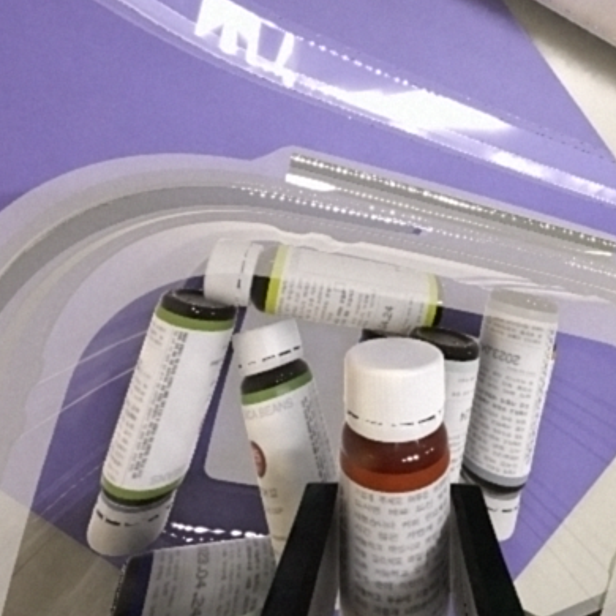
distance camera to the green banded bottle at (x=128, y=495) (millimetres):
135
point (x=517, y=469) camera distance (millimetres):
110
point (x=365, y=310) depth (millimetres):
117
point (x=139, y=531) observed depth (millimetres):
141
